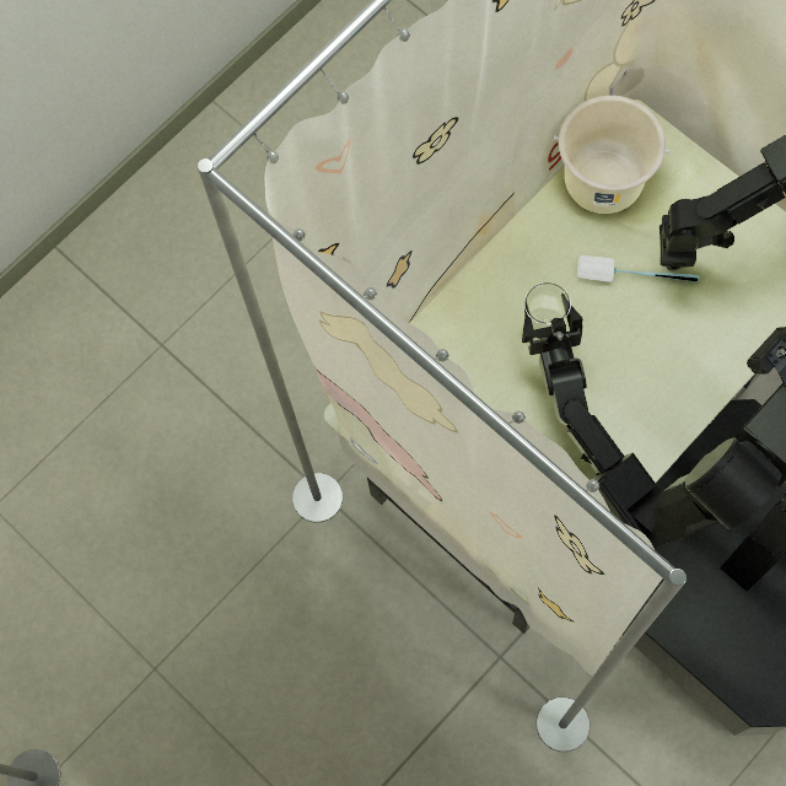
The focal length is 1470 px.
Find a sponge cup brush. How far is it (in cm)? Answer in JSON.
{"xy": [585, 267], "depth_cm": 306.4}
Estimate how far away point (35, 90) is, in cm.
343.1
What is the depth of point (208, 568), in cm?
369.5
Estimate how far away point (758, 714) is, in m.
3.305
